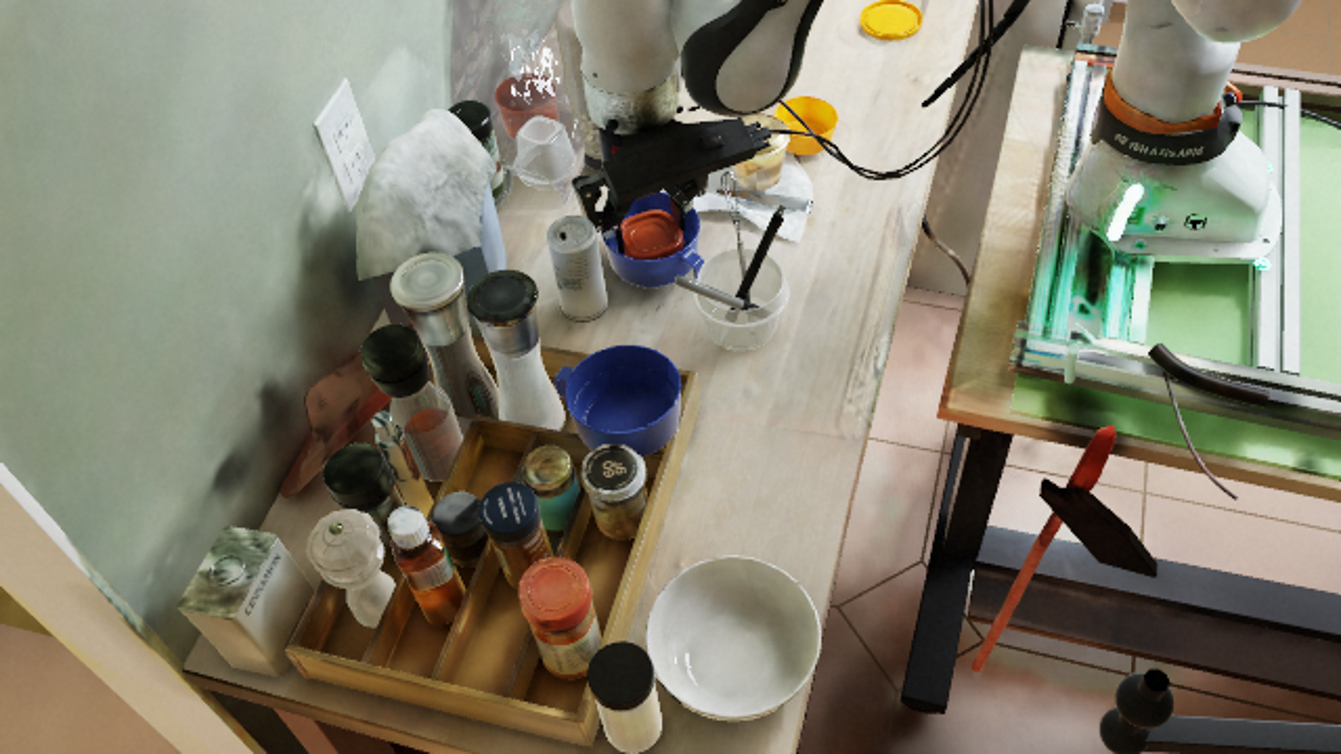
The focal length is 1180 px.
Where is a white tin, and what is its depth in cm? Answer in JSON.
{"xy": [258, 572], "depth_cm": 95.3}
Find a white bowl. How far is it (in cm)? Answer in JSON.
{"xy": [721, 648], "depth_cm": 100.1}
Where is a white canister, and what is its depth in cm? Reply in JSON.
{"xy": [579, 273], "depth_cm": 118.8}
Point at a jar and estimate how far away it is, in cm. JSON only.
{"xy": [621, 664], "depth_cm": 89.0}
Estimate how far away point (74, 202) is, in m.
0.809
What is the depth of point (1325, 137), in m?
1.408
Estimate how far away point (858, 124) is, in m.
1.412
